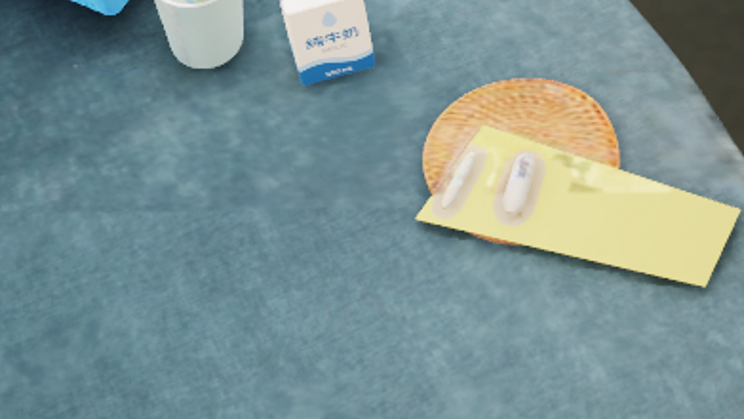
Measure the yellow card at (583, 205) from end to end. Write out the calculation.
True size: about 22.5 cm
Edges: (449, 172), (726, 241)
Apparent size = sqrt((726 - 449)^2 + (241 - 172)^2) = 285 px
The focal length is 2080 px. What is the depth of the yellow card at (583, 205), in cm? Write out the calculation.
Distance from the camera = focal length * true size / apparent size = 2080 * 22.5 / 285 = 164.2 cm
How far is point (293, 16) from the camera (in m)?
1.697
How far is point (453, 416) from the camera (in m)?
1.587
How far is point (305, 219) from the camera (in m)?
1.706
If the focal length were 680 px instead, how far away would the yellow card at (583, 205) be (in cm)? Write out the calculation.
Distance from the camera = focal length * true size / apparent size = 680 * 22.5 / 285 = 53.7 cm
